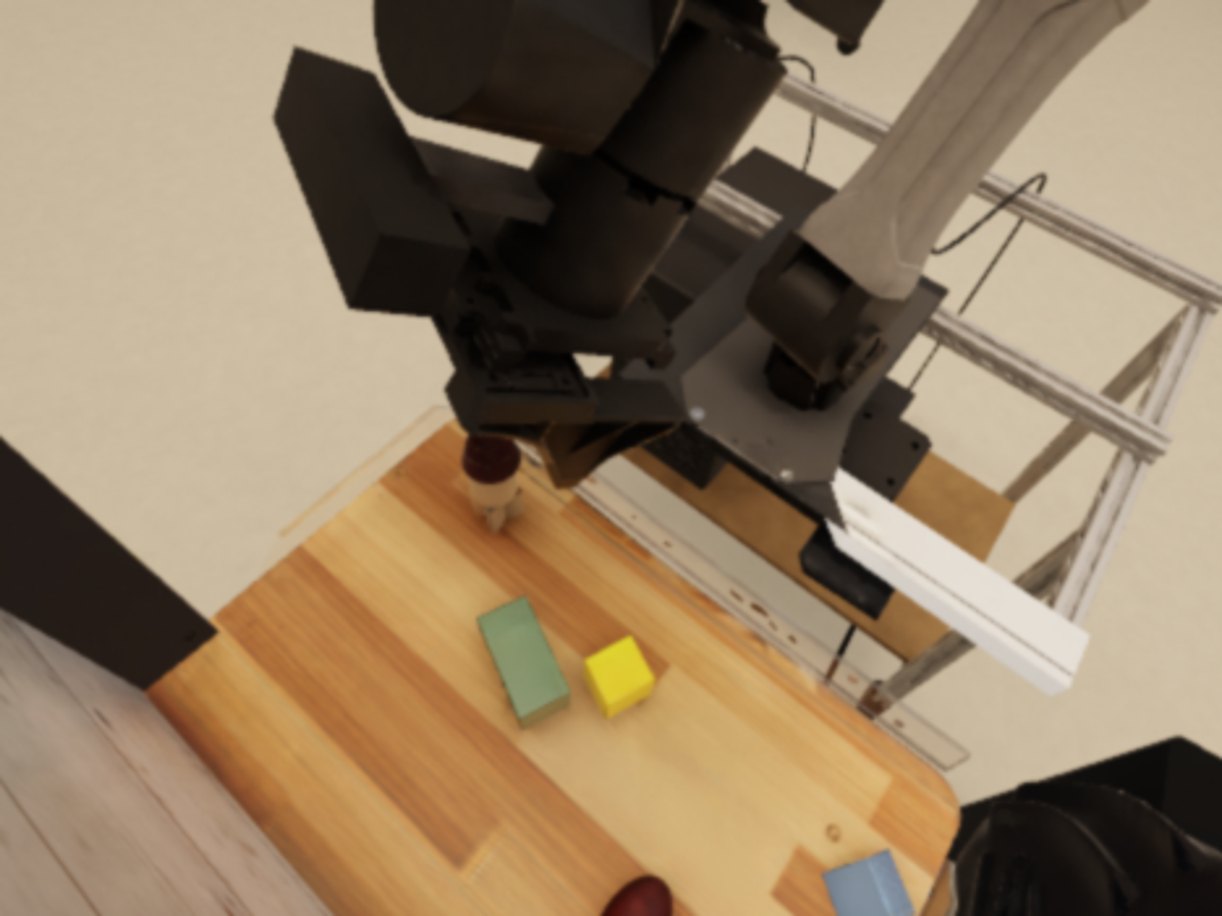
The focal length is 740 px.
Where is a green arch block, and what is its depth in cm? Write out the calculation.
Pixel: (532, 694)
Opposite edges: (501, 607), (548, 717)
Apparent size = sqrt((548 - 501)^2 + (717 - 607)^2) = 120 px
True size ≈ 6.4 cm
Distance = focal length * true size / apparent size = 740 * 6.4 / 120 = 39.5 cm
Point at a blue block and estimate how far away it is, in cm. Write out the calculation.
Pixel: (872, 898)
Opposite edges: (834, 908), (902, 883)
Apparent size = sqrt((902 - 834)^2 + (908 - 883)^2) = 72 px
True size ≈ 3.7 cm
Distance = focal length * true size / apparent size = 740 * 3.7 / 72 = 38.0 cm
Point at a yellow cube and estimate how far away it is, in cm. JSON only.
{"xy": [616, 663], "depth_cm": 40.5}
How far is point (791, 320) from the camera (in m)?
0.44
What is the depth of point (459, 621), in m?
0.44
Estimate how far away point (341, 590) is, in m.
0.45
